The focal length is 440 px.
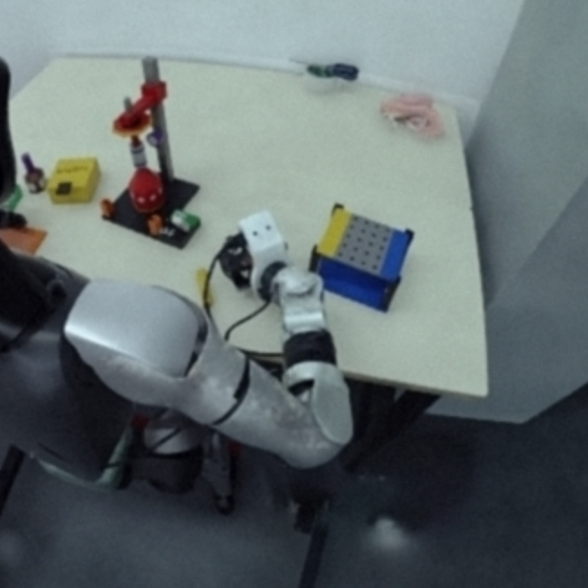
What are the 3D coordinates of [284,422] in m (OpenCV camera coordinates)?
(-0.007, 0.106, 0.353)

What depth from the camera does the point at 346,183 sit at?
0.836 meters

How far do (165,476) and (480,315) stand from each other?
0.563 metres

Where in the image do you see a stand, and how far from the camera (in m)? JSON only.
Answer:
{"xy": [172, 234], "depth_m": 0.703}

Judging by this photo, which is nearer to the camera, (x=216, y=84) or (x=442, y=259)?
(x=442, y=259)

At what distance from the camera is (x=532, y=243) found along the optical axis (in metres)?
0.706

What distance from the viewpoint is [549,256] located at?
704 mm

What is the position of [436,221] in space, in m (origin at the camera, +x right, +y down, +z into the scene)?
(0.274, -0.136, 0.801)

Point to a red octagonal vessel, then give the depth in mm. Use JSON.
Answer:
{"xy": [149, 183], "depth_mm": 698}

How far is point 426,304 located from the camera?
0.693 m

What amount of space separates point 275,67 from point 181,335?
0.991 meters

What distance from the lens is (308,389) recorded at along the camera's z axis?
0.417m

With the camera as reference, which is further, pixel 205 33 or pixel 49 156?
pixel 205 33

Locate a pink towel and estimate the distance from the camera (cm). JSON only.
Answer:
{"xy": [413, 104], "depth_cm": 94.3}

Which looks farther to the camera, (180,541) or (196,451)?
(180,541)

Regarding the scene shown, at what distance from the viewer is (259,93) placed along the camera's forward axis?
39.43 inches

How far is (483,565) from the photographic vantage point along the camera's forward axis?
43.82 inches

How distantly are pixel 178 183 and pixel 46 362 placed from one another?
56.7 centimetres

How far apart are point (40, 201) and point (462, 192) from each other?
0.859 metres

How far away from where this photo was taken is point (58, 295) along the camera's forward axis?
1.041 ft
